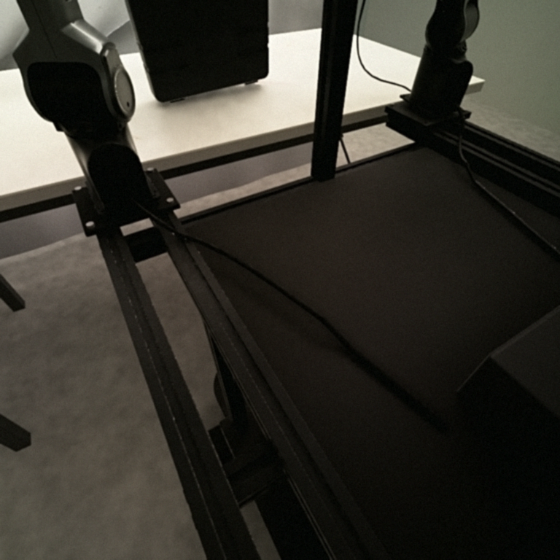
Tell me which of the point at (157,520) and the point at (196,394) is more distant from the lens. -> The point at (196,394) is farther.
What's the distance from my viewpoint to the point at (557,162)? -> 55.8 cm, roughly.
The point at (341,150) and the point at (100,302): which is further from the camera? -> The point at (341,150) is the more distant one.
What distance is the point at (192,141) from the camera at? -> Estimated at 62.6 cm.
Between the point at (100,302) and the point at (341,150), what's the distance? -> It's about 164.9 cm.
Distance, the point at (557,162) to the point at (192,141)? -> About 62.3 cm, straight-line.
